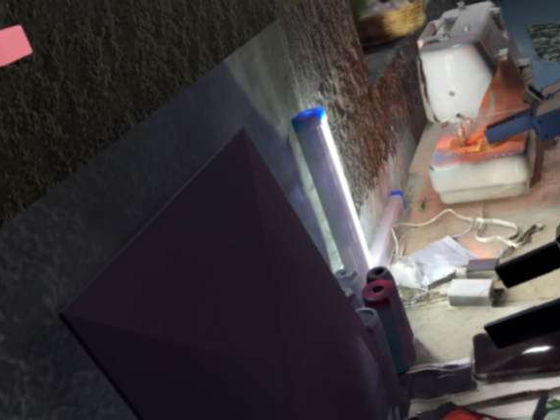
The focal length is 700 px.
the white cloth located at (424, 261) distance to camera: 112.5 cm.
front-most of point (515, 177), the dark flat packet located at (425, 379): The dark flat packet located at (425, 379).
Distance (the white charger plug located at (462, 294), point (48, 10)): 67.0 cm.
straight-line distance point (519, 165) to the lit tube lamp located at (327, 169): 42.8 cm.
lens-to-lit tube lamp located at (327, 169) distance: 94.2 cm.
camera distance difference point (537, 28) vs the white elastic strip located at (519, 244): 155.6 cm.
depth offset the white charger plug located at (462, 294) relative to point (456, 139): -34.8 cm.
